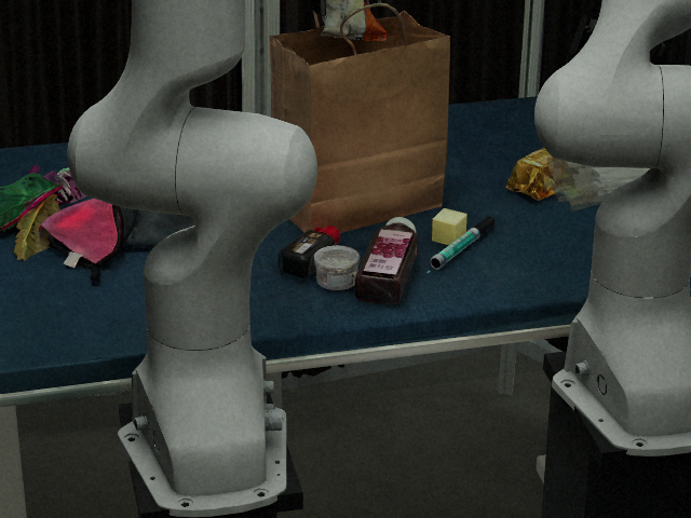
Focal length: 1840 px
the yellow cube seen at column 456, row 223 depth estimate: 2.41 metres
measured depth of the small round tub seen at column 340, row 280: 2.31 metres
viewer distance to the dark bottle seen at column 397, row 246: 2.34 metres
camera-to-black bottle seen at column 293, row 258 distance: 2.34 metres
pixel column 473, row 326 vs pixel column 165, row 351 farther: Pixel column 473, row 326
